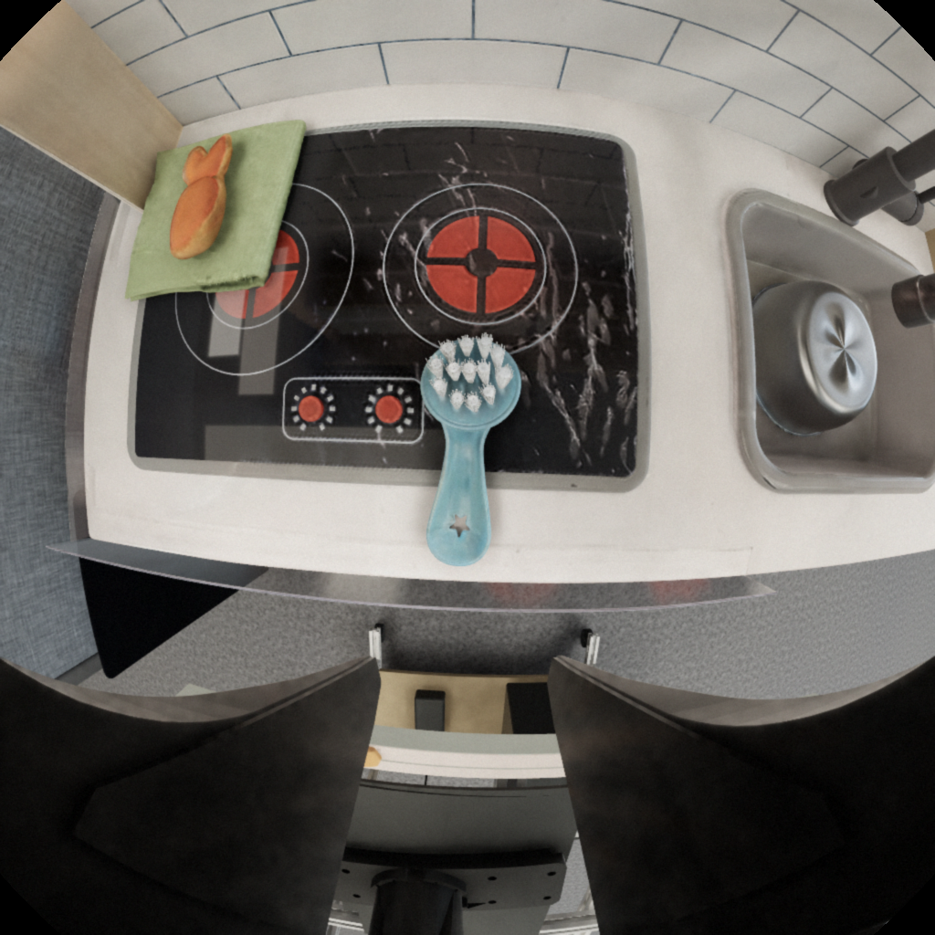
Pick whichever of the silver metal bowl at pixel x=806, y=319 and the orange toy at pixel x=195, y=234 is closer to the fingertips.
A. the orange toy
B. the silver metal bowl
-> A. the orange toy
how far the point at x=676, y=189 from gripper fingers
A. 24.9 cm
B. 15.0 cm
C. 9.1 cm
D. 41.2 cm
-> A. 24.9 cm
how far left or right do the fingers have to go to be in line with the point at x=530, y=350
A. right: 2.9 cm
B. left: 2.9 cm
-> A. right: 2.9 cm
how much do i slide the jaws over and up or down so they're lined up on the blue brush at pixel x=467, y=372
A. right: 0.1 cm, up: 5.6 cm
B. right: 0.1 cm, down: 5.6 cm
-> A. right: 0.1 cm, up: 5.6 cm
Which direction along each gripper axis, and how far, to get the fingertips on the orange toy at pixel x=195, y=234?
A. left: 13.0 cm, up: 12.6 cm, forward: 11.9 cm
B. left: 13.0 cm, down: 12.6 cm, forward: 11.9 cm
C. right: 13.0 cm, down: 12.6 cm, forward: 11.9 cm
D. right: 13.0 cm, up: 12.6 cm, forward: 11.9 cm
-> A. left: 13.0 cm, up: 12.6 cm, forward: 11.9 cm
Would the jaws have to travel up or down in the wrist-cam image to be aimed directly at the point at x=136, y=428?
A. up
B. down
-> A. up
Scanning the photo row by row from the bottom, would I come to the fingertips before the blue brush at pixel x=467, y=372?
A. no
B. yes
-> B. yes
